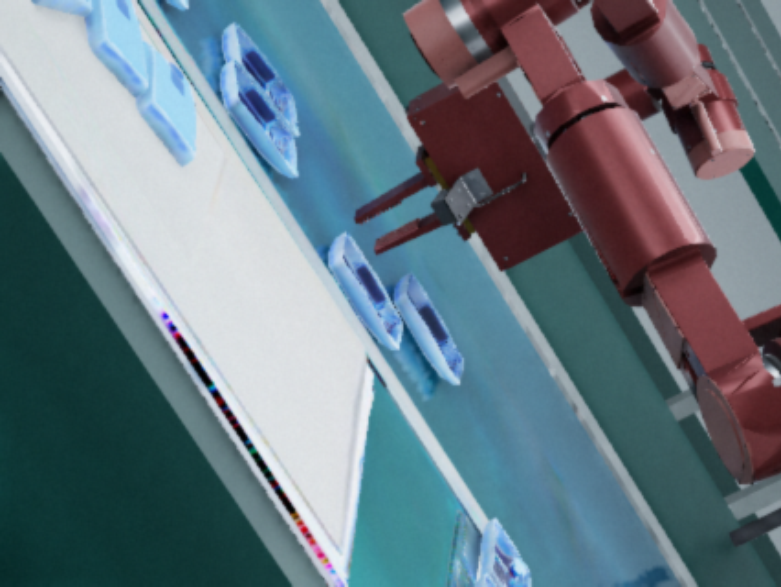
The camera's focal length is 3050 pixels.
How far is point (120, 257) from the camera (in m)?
2.11
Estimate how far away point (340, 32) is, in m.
3.04
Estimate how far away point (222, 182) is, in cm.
237.4
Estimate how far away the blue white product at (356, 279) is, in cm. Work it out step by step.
True size: about 10.8 cm
Edges: (333, 241), (399, 346)
Size in pixels = sqrt((399 - 333)^2 + (346 - 241)^2) = 124 px
Depth = focal length * true size / size in pixels = 3050 * 10.8 / 124 = 265.6 cm
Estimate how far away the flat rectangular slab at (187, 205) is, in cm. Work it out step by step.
True size: about 41.7 cm
Edges: (58, 11), (355, 457)
Size in pixels = sqrt((355 - 58)^2 + (457 - 11)^2) = 536 px
Depth = focal length * true size / size in pixels = 3050 * 41.7 / 536 = 237.3 cm
